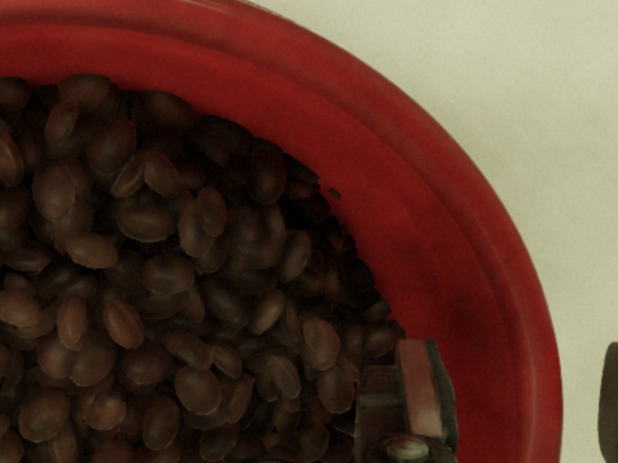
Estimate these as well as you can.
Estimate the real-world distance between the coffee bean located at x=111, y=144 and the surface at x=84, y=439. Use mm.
approx. 57 millimeters

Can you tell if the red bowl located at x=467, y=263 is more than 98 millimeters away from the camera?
yes

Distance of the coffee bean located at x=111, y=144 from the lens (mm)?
approx. 157 millimeters

